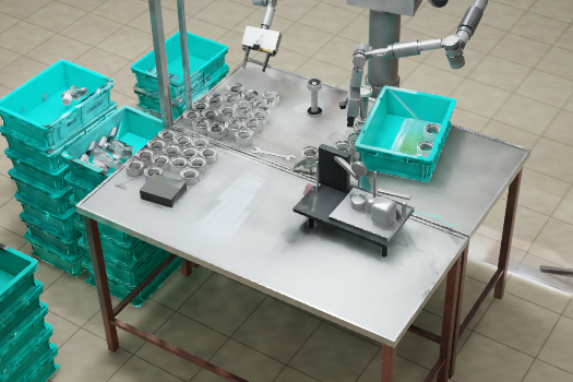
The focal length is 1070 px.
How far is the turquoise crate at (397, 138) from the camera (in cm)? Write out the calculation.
True size ≈ 36.1 cm
Edges: (363, 124), (445, 141)
Apparent size = √((445 - 363)² + (141 - 124)²) = 84 px
Distance = focal length × true size / apparent size = 1070 × 36.1 / 84 = 459.8 cm
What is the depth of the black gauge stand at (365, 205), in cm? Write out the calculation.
True size ≈ 38.2 cm
Edges: (314, 184), (404, 222)
Apparent size = √((404 - 314)² + (222 - 184)²) = 98 px
Distance = focal length × true size / apparent size = 1070 × 38.2 / 98 = 417.1 cm
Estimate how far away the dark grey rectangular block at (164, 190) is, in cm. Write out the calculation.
True size ≈ 15.6 cm
Edges: (144, 184), (182, 195)
Apparent size = √((182 - 144)² + (195 - 184)²) = 40 px
Distance = focal length × true size / apparent size = 1070 × 15.6 / 40 = 417.3 cm
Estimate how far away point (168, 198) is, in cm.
410.5
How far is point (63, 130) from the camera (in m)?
4.561
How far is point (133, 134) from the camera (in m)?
4.807
